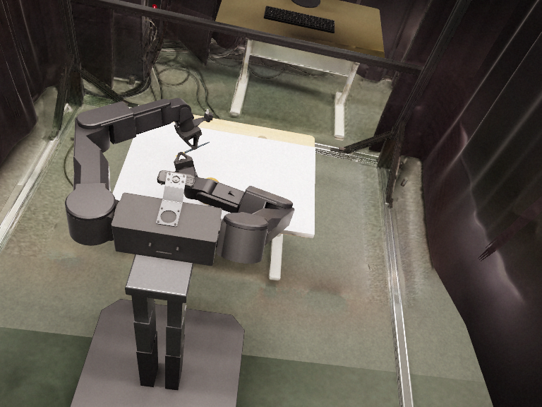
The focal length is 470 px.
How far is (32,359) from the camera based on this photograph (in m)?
2.022

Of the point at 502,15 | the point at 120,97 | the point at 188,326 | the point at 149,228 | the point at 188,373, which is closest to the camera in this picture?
the point at 149,228

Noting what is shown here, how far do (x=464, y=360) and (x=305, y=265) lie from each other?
931 millimetres

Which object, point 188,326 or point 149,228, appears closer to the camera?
point 149,228

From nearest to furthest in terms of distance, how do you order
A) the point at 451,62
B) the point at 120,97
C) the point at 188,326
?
the point at 188,326 → the point at 451,62 → the point at 120,97

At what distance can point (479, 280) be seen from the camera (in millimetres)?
2400

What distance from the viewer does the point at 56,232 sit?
242.6 cm

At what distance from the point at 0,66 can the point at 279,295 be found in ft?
6.123

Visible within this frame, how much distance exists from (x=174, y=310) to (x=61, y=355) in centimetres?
108.1

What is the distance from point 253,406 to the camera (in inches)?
81.14

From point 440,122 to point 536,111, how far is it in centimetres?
101.1

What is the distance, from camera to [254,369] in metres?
2.162

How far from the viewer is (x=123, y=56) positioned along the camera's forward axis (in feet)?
10.016

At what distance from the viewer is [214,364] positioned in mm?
1893

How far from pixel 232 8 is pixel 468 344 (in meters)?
2.286

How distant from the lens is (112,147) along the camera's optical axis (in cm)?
285.4

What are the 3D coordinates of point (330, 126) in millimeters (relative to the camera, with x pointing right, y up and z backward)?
(425, 545, -3333)

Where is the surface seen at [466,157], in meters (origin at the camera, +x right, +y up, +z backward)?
(1.089, 0.253, -2.603)

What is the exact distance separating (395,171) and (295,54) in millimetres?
1093

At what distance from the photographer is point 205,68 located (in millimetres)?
3495

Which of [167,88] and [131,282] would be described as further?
[167,88]

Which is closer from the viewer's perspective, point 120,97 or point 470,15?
point 470,15

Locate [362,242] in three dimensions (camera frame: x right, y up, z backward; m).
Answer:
(0.534, -0.229, -2.735)
